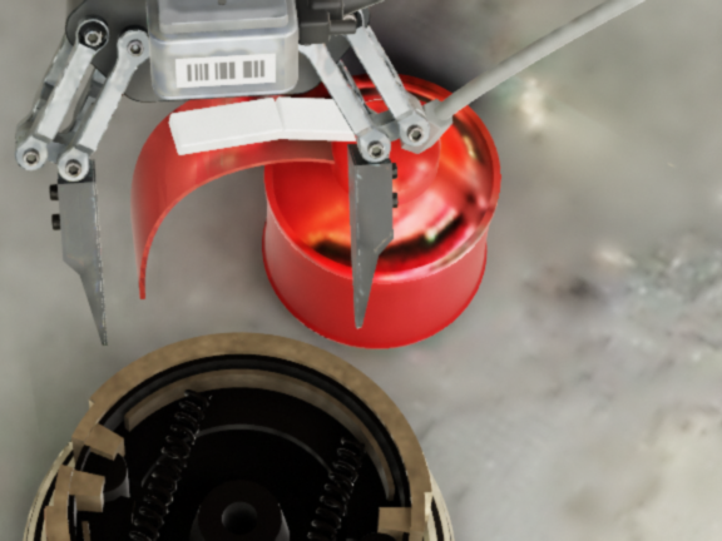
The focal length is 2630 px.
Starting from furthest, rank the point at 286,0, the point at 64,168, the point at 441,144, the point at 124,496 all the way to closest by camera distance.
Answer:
the point at 441,144 > the point at 124,496 > the point at 64,168 > the point at 286,0

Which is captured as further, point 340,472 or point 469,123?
point 469,123

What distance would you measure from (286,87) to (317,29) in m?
0.019

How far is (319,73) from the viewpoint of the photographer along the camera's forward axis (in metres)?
0.802

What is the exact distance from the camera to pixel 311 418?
896 millimetres

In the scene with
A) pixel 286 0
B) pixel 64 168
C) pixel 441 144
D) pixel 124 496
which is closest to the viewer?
pixel 286 0

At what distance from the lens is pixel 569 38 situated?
2.859ft

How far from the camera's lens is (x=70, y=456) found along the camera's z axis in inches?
36.10

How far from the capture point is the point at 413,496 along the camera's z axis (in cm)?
86.8

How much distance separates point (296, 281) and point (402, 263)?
1.90 inches

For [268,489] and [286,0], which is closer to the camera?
[286,0]

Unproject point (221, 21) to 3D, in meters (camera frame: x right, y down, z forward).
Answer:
(-0.039, -0.069, 0.731)

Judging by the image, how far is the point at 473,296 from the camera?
981 millimetres

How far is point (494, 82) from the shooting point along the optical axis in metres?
0.889

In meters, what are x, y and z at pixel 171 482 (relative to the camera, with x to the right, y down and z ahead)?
(-0.063, 0.071, 0.875)

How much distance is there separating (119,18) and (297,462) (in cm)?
19.8

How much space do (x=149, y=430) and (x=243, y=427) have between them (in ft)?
0.105

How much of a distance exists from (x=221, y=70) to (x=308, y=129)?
0.160 metres

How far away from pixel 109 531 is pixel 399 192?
155mm

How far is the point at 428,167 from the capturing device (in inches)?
36.11

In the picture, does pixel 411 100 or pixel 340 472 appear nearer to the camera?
pixel 411 100

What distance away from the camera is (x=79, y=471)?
869 millimetres

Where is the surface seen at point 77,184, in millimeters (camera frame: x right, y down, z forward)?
(-88, -27, 816)
